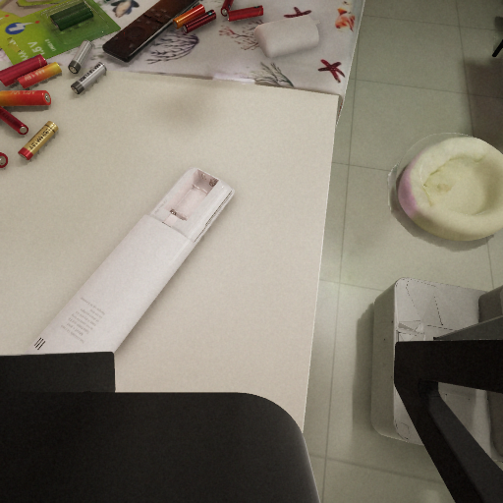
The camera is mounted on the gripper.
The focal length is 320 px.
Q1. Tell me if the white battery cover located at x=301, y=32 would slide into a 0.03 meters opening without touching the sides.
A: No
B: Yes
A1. A

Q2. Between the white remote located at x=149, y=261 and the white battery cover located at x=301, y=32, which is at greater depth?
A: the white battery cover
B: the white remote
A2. A

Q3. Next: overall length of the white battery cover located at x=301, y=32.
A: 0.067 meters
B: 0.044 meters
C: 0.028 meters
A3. A

